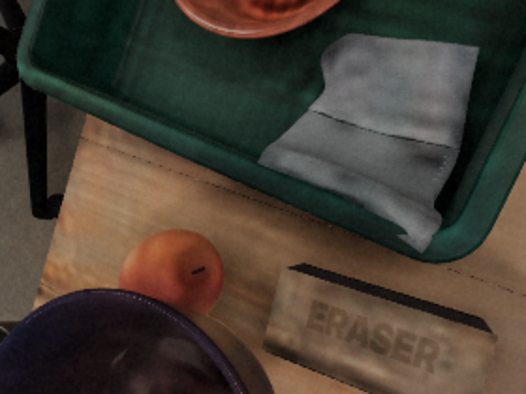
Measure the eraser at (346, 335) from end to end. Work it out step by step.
Actual size ≈ 12.8 cm
Endpoints: (270, 312), (486, 378)
Size in pixels = √((486 − 270)² + (378 − 312)²) = 226 px
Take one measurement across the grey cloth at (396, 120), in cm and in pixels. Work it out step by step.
Actual size ≈ 10.2 cm
Endpoints: (325, 81), (458, 155)
Size in pixels = √((458 − 325)² + (155 − 81)²) = 152 px
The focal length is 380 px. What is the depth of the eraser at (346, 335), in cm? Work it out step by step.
Distance = focal length × actual size ÷ size in pixels = 380 × 12.8 ÷ 226 = 21.5 cm
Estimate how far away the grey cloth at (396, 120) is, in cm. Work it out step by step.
Distance = focal length × actual size ÷ size in pixels = 380 × 10.2 ÷ 152 = 25.5 cm
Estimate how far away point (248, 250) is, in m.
0.30
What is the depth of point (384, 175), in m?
0.23
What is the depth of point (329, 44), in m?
0.27
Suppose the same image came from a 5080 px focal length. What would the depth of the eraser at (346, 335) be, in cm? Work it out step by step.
Distance = focal length × actual size ÷ size in pixels = 5080 × 12.8 ÷ 226 = 287.7 cm
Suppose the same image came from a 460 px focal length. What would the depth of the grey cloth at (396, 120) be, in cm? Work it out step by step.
Distance = focal length × actual size ÷ size in pixels = 460 × 10.2 ÷ 152 = 30.9 cm
